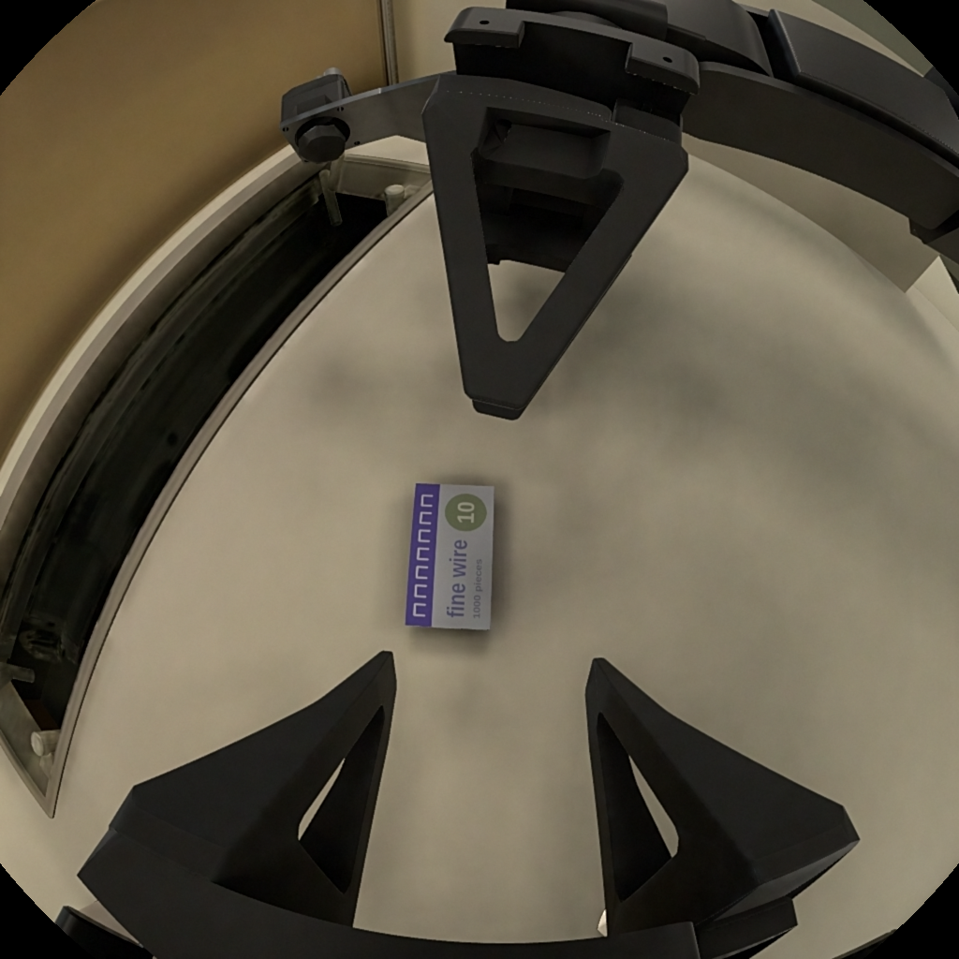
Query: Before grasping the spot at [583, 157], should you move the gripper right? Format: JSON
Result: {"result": true}
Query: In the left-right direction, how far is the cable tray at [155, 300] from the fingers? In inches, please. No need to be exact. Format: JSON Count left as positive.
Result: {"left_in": 7}
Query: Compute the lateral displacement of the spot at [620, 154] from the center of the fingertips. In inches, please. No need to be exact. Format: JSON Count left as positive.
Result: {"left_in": -1}
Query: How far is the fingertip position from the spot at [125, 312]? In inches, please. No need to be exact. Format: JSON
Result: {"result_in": 8}
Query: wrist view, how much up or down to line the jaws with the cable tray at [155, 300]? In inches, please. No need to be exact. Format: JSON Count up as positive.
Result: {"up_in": 5}
